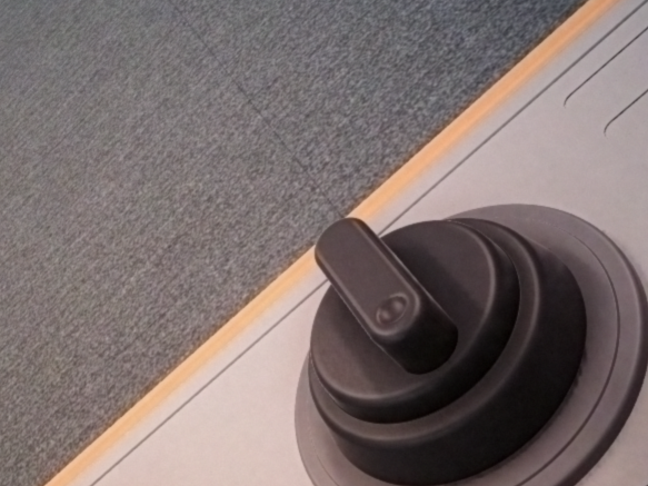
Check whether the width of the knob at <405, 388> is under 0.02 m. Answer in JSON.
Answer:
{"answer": false}
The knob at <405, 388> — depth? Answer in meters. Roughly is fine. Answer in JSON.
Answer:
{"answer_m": 0.11}
